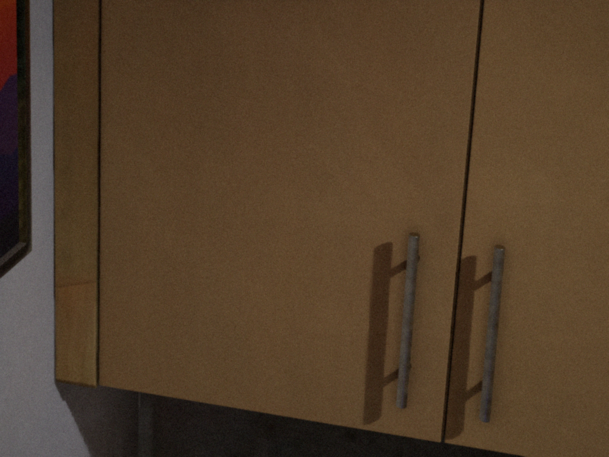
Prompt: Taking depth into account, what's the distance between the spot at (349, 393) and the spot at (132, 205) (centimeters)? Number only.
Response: 32

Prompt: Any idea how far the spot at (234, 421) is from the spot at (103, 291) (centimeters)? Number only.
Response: 42

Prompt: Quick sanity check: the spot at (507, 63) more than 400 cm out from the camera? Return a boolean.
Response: False

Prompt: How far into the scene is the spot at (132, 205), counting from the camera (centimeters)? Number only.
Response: 187

